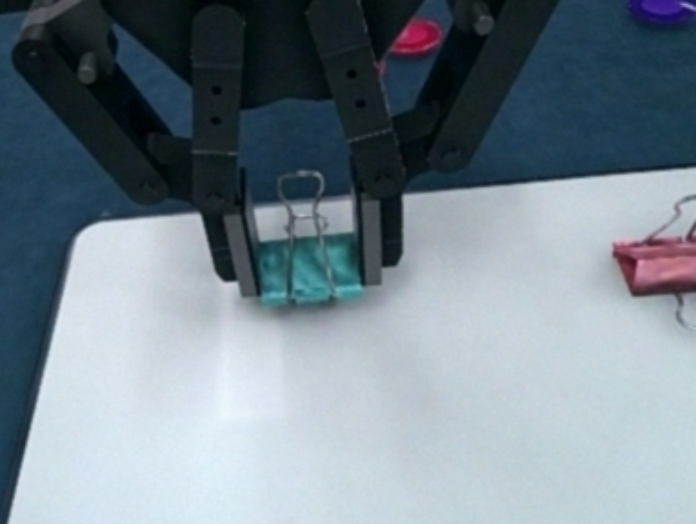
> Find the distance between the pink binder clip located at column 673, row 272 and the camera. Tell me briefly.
Around 269 mm.
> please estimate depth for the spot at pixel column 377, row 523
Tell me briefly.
Roughly 219 mm.
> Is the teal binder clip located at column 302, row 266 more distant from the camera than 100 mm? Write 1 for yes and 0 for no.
1
